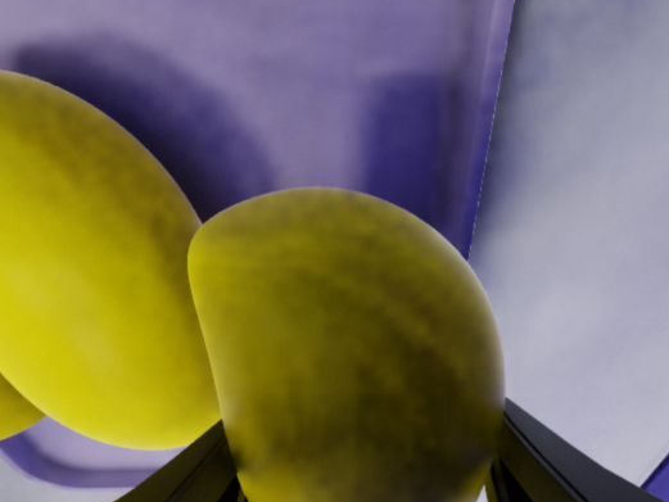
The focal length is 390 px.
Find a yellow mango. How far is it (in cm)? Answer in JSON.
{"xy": [307, 376], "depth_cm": 5.4}
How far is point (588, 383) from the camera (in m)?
0.18
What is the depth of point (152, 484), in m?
0.06
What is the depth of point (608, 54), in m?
0.10
